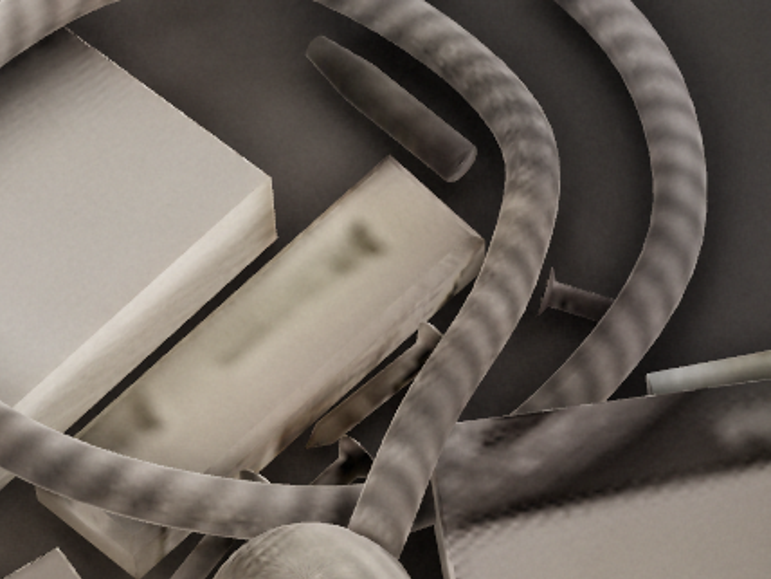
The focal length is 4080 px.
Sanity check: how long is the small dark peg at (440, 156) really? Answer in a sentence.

The longest side of the small dark peg at (440, 156) is approximately 0.029 m.

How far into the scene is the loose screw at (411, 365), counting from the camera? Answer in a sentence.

The loose screw at (411, 365) lies at roughly 0.526 m from the camera.

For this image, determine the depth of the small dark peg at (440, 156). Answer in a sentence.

Seen from the camera, the small dark peg at (440, 156) lies at a depth of 0.542 m.

